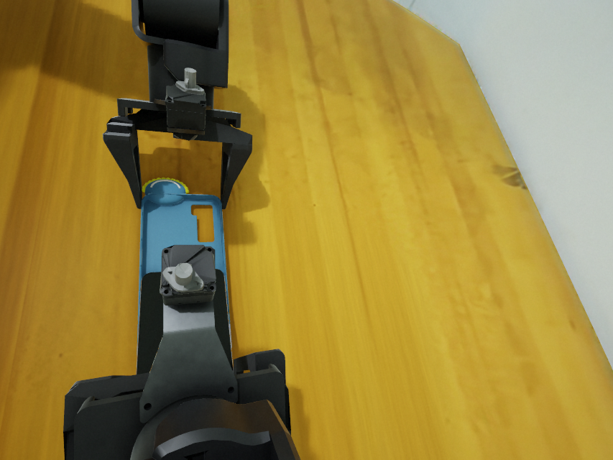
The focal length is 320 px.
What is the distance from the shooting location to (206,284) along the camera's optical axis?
158 mm

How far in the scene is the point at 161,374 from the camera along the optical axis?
158 millimetres

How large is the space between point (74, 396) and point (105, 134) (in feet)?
0.65

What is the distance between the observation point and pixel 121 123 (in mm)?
293

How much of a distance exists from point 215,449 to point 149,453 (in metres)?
0.03

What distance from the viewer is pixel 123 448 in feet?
0.50

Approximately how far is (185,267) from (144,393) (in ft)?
0.22

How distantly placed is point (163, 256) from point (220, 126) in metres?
0.18

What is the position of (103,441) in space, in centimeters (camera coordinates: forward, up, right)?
(15.1, -10.0, -9.6)

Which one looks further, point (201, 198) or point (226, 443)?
point (201, 198)

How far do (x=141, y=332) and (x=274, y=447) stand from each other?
0.617 feet

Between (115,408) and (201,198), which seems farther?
(201,198)

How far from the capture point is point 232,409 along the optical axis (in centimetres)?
14.6

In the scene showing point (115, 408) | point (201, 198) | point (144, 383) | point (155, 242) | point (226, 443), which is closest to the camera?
point (226, 443)

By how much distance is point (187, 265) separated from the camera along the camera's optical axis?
146 mm

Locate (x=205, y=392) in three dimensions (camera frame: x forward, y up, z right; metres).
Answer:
(0.165, -0.084, -0.053)

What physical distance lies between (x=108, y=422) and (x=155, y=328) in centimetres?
12.4

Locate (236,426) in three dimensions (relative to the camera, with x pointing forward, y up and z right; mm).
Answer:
(131, -81, -29)

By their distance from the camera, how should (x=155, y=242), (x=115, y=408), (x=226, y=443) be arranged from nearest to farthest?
1. (x=226, y=443)
2. (x=115, y=408)
3. (x=155, y=242)

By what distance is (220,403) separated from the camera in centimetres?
14.7

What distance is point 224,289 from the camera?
1.013 ft

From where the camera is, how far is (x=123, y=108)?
0.26 metres

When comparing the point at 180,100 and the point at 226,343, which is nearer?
the point at 180,100
